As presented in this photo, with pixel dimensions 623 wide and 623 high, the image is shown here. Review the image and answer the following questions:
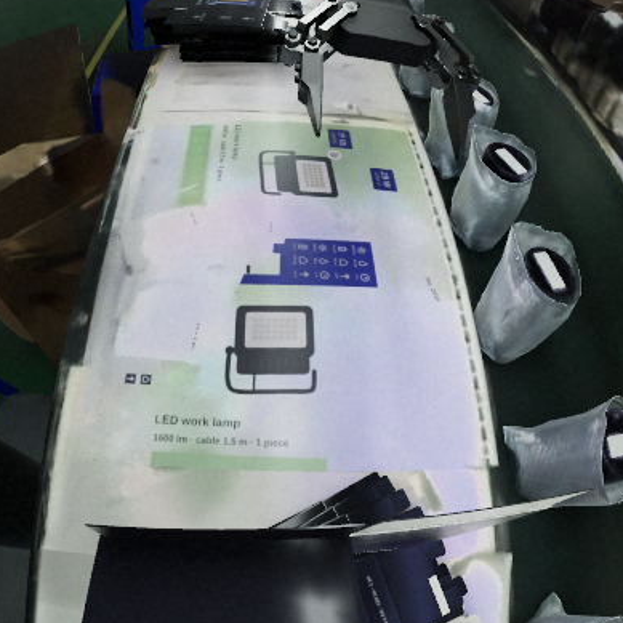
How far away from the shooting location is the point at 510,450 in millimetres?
428

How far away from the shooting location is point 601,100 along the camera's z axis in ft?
2.634

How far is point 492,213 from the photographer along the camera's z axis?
19.86 inches

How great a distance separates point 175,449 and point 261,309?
161 millimetres

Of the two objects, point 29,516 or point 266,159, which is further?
point 266,159

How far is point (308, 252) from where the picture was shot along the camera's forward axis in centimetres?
50.1

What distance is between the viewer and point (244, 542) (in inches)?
4.74

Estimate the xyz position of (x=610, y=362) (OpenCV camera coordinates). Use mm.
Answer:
(394, 57, 514)

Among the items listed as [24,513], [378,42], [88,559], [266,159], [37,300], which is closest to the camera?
[378,42]

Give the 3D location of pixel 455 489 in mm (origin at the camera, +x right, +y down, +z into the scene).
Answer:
(137, 159, 389)

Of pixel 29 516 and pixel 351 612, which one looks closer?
pixel 351 612

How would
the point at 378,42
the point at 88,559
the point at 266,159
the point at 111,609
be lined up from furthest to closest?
1. the point at 266,159
2. the point at 88,559
3. the point at 378,42
4. the point at 111,609

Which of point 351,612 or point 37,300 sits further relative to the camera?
point 37,300

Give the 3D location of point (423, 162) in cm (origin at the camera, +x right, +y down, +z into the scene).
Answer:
(16.0, -20.8, 61.2)

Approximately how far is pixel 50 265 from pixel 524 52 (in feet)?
3.922

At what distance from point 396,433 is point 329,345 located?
106 millimetres

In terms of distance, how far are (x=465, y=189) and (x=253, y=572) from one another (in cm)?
50.0

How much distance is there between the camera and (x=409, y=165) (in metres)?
0.603

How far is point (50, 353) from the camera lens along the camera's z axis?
42.03 inches

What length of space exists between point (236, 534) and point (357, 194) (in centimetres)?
50.2

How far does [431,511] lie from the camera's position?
0.375 meters

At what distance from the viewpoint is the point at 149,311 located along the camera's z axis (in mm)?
438

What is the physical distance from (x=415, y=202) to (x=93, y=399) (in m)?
0.438
